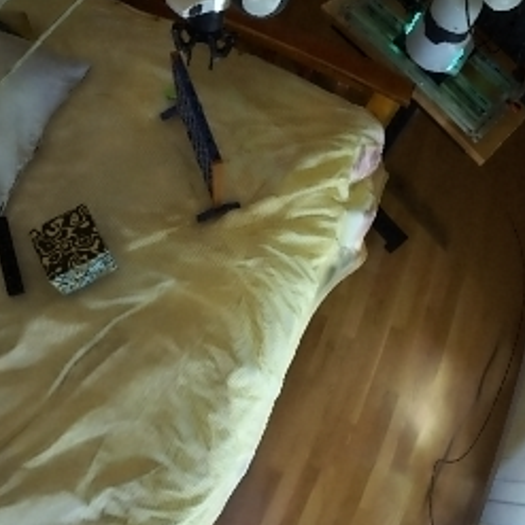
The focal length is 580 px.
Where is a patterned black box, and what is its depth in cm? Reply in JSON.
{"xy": [86, 253], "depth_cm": 107.1}
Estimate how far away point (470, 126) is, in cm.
132.0
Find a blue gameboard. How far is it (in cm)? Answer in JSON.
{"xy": [209, 151], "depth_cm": 101.7}
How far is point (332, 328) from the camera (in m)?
1.954
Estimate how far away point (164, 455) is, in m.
1.021
